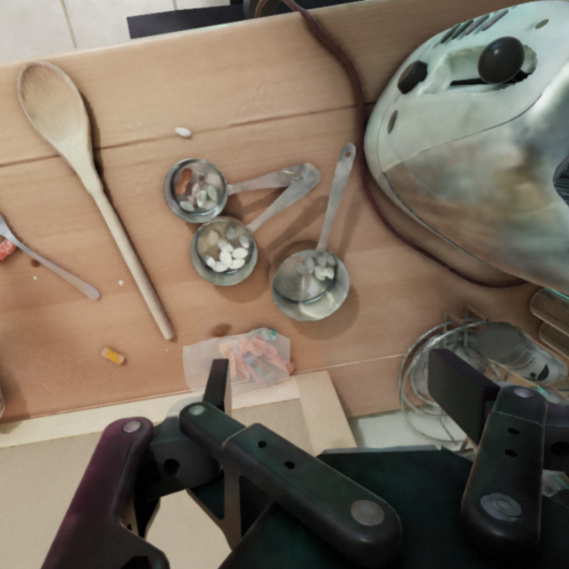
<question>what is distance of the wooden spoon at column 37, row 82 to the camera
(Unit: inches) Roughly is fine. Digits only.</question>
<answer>12</answer>
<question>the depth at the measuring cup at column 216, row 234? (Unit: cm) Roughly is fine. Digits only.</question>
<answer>38</answer>
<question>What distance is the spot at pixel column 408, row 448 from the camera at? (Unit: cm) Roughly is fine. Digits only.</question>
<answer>10</answer>
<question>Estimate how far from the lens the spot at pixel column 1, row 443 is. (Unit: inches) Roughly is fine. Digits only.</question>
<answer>16</answer>
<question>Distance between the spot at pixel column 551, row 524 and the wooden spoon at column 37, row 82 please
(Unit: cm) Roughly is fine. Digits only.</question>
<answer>42</answer>
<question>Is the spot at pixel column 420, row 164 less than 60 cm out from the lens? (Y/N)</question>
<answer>Y</answer>
